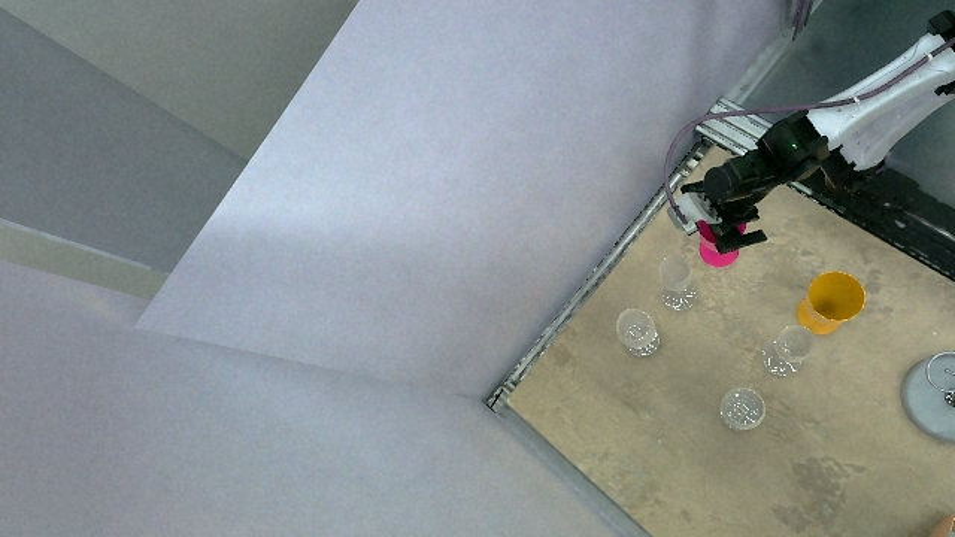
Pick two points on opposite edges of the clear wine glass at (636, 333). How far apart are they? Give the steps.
Physical span ≈ 6.7 cm
Opposite edges: (625, 345), (652, 318)
Span in pixels = √((652 - 625)² + (345 - 318)²) = 38 px
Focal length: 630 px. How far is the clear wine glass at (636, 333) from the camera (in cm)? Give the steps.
Depth = focal length × physical span / span in pixels = 630 × 6.7 / 38 = 111.1 cm
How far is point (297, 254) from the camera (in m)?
0.639
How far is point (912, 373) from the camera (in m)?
1.100
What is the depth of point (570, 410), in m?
1.292
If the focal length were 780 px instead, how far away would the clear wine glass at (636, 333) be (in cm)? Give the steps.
Depth = focal length × physical span / span in pixels = 780 × 6.7 / 38 = 137.5 cm
